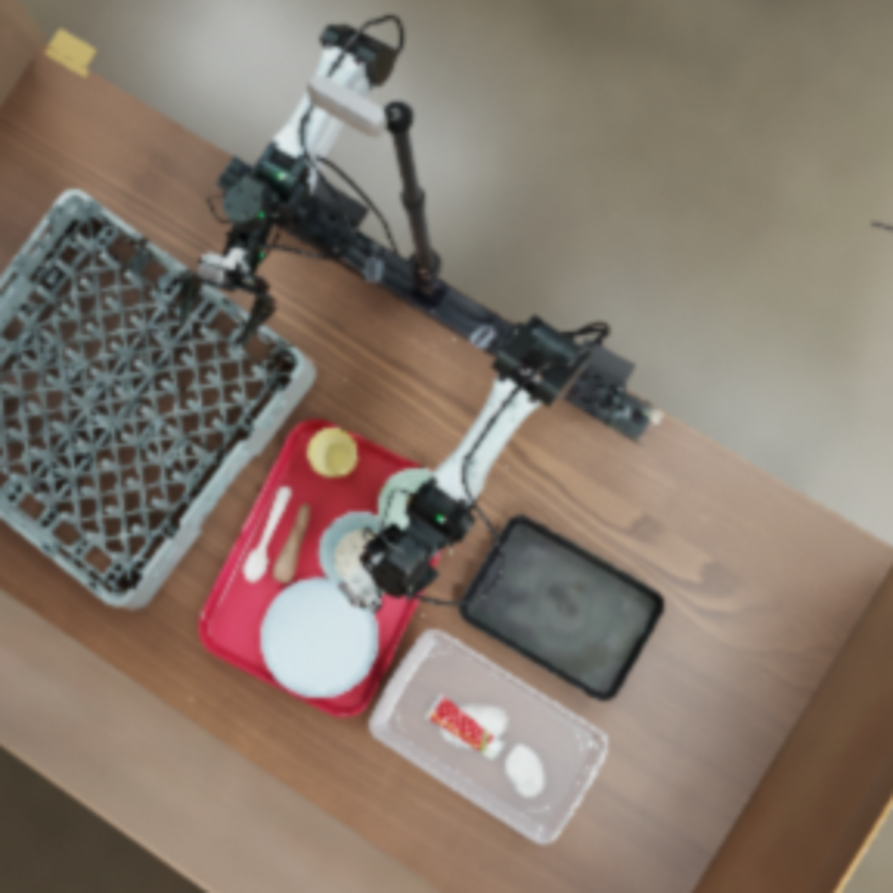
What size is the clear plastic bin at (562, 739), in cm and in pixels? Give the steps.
Actual span ≈ 32.7 cm
Edge pixels: (394, 677), (582, 795)
Span in pixels = sqrt((582 - 394)^2 + (795 - 677)^2) = 222 px
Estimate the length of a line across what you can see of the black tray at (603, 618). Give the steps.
Actual span ≈ 19.3 cm
Edge pixels: (531, 660), (594, 552)
Span in pixels = sqrt((594 - 531)^2 + (660 - 552)^2) = 125 px
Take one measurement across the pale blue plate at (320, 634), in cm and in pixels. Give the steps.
Actual span ≈ 18.4 cm
Edge pixels: (270, 605), (363, 675)
Span in pixels = sqrt((363 - 270)^2 + (675 - 605)^2) = 116 px
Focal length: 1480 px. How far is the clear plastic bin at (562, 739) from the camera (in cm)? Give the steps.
Distance = focal length * actual span / span in pixels = 1480 * 32.7 / 222 = 218.0 cm
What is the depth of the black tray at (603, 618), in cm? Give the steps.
Distance = focal length * actual span / span in pixels = 1480 * 19.3 / 125 = 228.5 cm
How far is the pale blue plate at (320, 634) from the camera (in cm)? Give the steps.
Distance = focal length * actual span / span in pixels = 1480 * 18.4 / 116 = 234.8 cm
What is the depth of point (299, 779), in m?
2.318
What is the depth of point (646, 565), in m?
2.294
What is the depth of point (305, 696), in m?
2.317
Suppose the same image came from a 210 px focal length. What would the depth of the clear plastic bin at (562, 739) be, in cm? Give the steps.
Distance = focal length * actual span / span in pixels = 210 * 32.7 / 222 = 30.9 cm
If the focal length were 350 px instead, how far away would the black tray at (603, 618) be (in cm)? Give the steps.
Distance = focal length * actual span / span in pixels = 350 * 19.3 / 125 = 54.0 cm
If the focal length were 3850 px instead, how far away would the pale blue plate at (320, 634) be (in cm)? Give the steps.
Distance = focal length * actual span / span in pixels = 3850 * 18.4 / 116 = 610.7 cm
